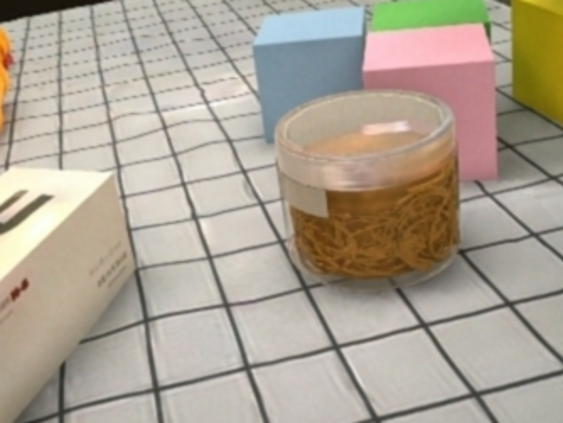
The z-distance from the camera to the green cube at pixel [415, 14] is 518 mm.
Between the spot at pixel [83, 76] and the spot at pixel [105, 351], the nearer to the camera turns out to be the spot at pixel [105, 351].
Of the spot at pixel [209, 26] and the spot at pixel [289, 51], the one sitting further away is the spot at pixel [209, 26].
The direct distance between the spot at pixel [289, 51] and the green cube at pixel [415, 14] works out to 85 mm.
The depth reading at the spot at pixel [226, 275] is 401 mm.
